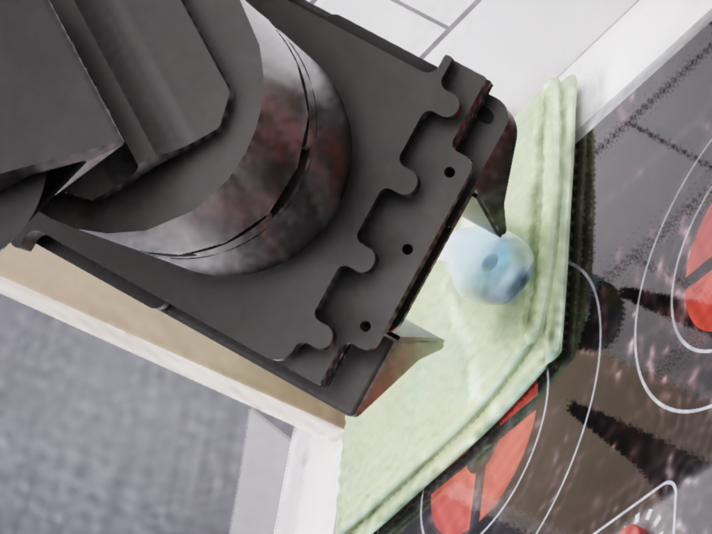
1. For this image, is the camera closer to the spot at pixel [28, 423] or not, when compared with the spot at pixel [111, 49]? Yes or no?
No.
2. Looking at this photo, what's the depth of the spot at pixel [669, 276]? I need it in metres. Tell me briefly.
Around 0.654 metres.
3. Can you estimate how far the spot at pixel [28, 423] is from the spot at pixel [111, 49]? I need it in metres. Tell me briefly.
About 0.408 metres apart.
4. Estimate depth: the spot at pixel [302, 229]. I need it in metres. Tell me briefly.
Looks like 0.593 metres.
5. What's the distance from my viewpoint to the spot at pixel [492, 9]? I need it in metres. Tell me briefly.
Its depth is about 0.763 metres.
